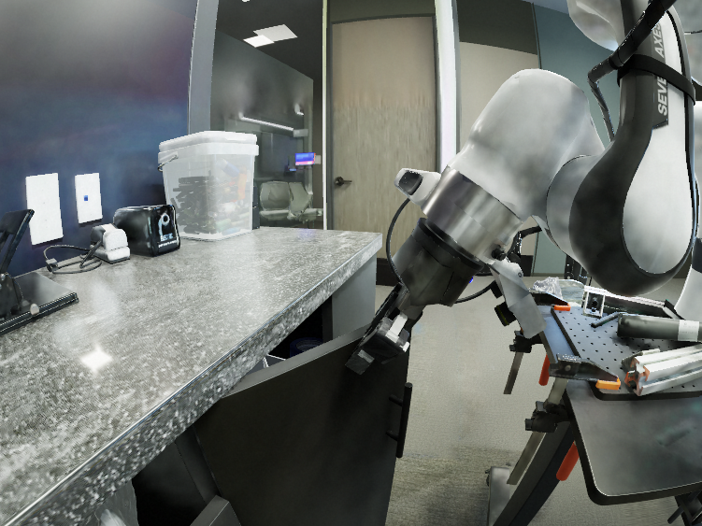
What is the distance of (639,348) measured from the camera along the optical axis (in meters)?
0.369

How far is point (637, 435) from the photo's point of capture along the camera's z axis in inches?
8.65

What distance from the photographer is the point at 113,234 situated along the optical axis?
19.91 inches

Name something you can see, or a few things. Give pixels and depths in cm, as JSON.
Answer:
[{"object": "black electric sharpener", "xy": [162, 227], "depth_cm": 56.1}, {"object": "dark grey cylinder", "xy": [625, 322], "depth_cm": 38.9}, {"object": "small white charger", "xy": [117, 247], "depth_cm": 51.4}]

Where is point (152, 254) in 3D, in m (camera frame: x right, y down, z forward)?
(-0.392, -0.017, 0.550)

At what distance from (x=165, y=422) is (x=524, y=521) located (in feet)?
2.695

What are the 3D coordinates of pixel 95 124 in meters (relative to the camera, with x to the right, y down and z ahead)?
(-0.630, -0.342, 0.561)

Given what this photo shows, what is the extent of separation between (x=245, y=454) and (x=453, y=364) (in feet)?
5.290

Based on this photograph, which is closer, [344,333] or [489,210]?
[489,210]

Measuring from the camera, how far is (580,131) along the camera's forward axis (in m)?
0.207

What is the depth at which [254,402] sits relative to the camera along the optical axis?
27.4 centimetres

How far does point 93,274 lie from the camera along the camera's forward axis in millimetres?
447

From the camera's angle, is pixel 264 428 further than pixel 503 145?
Yes

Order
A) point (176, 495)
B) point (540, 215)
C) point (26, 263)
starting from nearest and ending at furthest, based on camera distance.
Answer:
point (540, 215)
point (176, 495)
point (26, 263)

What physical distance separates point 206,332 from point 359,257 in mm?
373

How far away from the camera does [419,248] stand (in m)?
0.270

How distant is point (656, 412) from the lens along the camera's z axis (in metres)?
0.241

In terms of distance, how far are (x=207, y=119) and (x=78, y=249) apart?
626 mm
